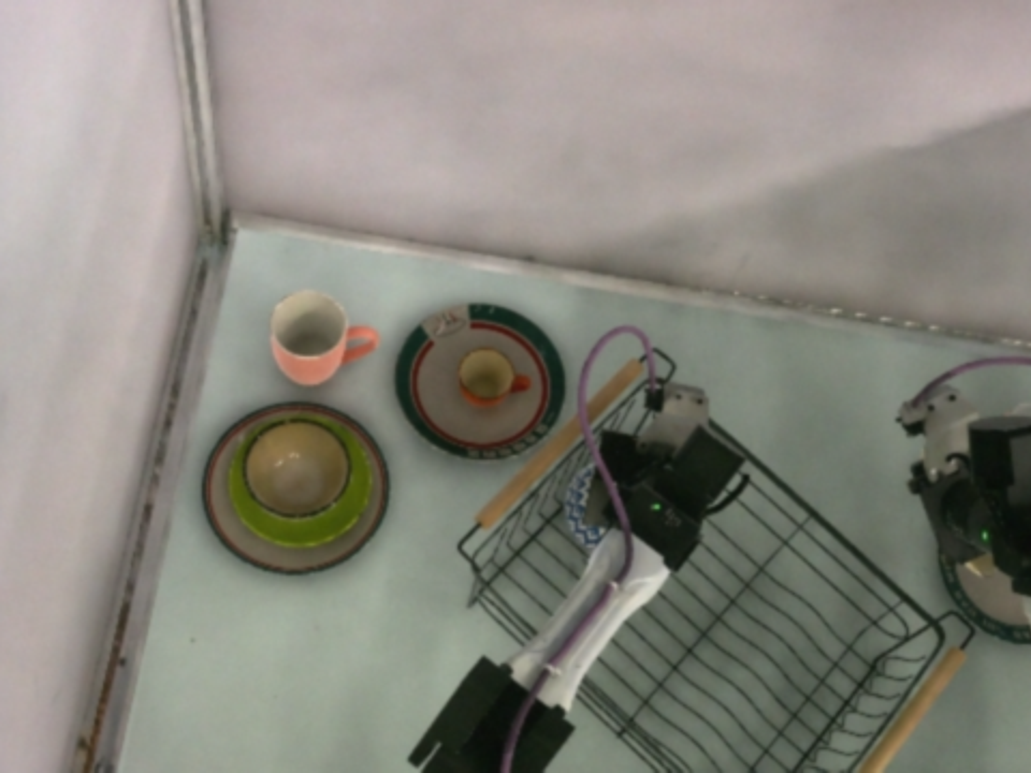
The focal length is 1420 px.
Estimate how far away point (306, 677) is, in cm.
149.6
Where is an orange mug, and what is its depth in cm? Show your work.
Pixel: (488, 387)
Opposite edges: (468, 401), (508, 360)
Apparent span = √((508 - 468)² + (401 - 360)²) = 57 px
Physical span ≈ 6.8 cm
Depth = focal length × physical span / apparent span = 1420 × 6.8 / 57 = 169.4 cm
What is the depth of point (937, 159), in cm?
151.0
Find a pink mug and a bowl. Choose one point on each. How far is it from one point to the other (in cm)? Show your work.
Pink mug: pixel (299, 348), depth ≈ 163.2 cm
Bowl: pixel (280, 479), depth ≈ 155.3 cm
Gap across the image ≈ 14.6 cm
Depth gap = 163.2 - 155.3 = 7.9 cm
Total distance = √(gap across the image² + depth gap²) = √(14.6² + 7.9²) = 16.6 cm
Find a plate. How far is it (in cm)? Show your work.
Pixel: (349, 540)
Opposite edges: (202, 488), (390, 488)
Apparent span = 390 - 202 = 188 px
Physical span ≈ 20.0 cm
Depth = focal length × physical span / apparent span = 1420 × 20.0 / 188 = 151.1 cm
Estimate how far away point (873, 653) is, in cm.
164.2
